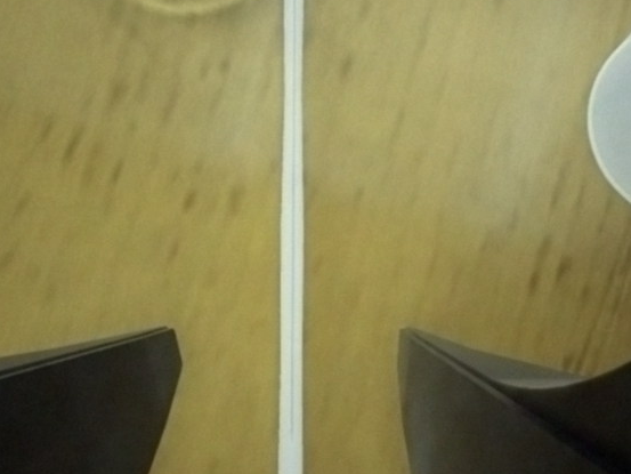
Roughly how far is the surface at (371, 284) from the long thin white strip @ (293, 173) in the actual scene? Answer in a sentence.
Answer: They're about 3.9 cm apart.
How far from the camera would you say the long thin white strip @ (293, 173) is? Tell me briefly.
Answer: Estimated at 16.0 cm.
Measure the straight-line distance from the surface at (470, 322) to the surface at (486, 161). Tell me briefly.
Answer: Just about 4.7 cm.
